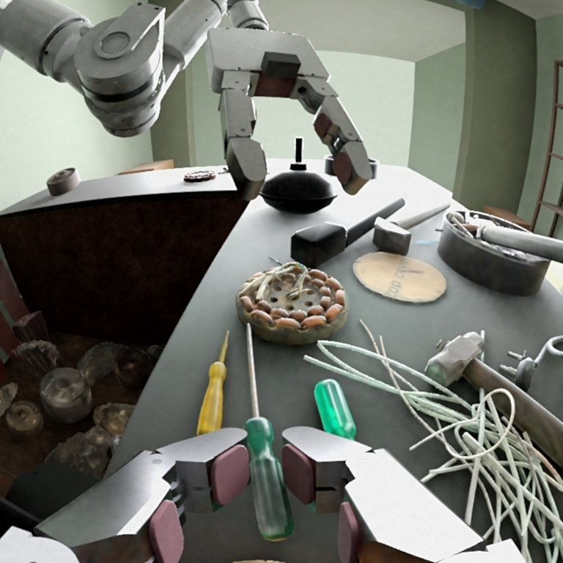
Next: the yellow screwdriver seen at <211, 405> or the black rounded vessel seen at <297, 188>, which is closer to the camera? The yellow screwdriver.
What's the camera's distance to the point at <119, 108>, in centimetres? Approximately 23.6 centimetres.
Estimate depth: the round beige disc seen at <396, 271>. In centimetres, please. Approximately 42.6 centimetres.
camera to the motor stator seen at <269, 302> distance pls
In centimetres, please. Approximately 32.7 centimetres.
How far is the point at <366, 252> from me, looking through this camera, in centimetres? Approximately 49.0 centimetres.
how far apart the black rounded vessel seen at <297, 188> and the point at <178, 229>
In centimetres, please. Approximately 56.6 centimetres.
Is the point at <65, 420> more remote from the camera than the point at <203, 22>? Yes.
depth of the point at <9, 429>
In centimetres, please. Approximately 76.8 centimetres.
